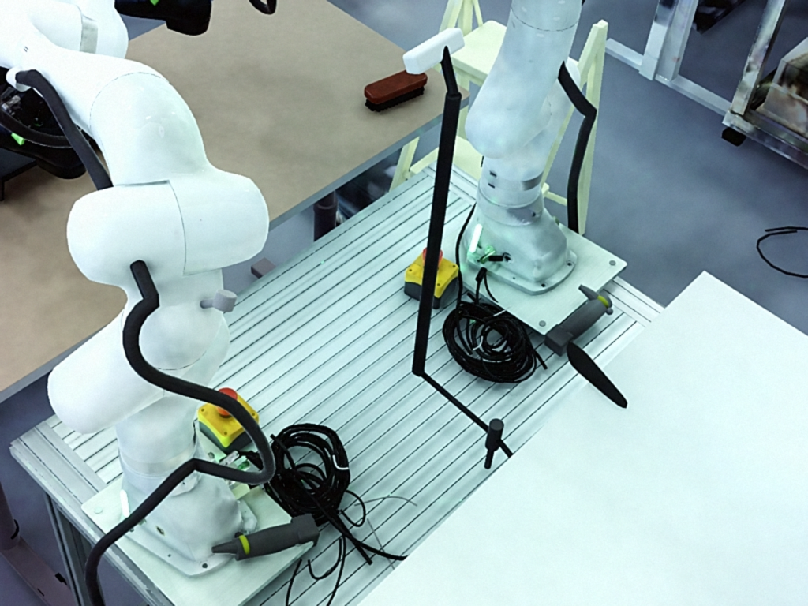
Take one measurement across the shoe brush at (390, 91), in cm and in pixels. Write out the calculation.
Real size ≈ 13.6 cm
Endpoints: (366, 101), (427, 77)
Size in the image = sqrt((427 - 366)^2 + (101 - 77)^2) = 66 px
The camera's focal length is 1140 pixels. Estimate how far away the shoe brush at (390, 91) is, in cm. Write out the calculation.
Distance = focal length * real size / size in the image = 1140 * 13.6 / 66 = 234.9 cm
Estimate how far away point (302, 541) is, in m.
1.742
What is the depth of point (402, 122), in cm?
226.8
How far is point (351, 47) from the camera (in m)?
2.419
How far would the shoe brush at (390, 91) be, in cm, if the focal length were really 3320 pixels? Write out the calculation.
Distance = focal length * real size / size in the image = 3320 * 13.6 / 66 = 684.1 cm
